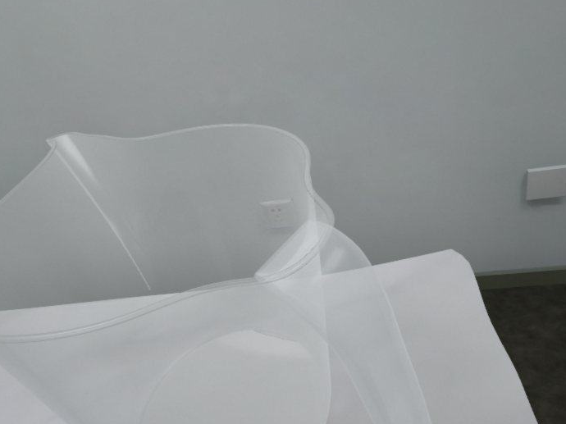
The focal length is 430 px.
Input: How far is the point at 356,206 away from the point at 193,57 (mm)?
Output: My estimate is 535 mm.
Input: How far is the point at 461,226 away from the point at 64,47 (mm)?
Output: My estimate is 1054 mm.
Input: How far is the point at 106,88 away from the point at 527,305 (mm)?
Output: My estimate is 1202 mm.
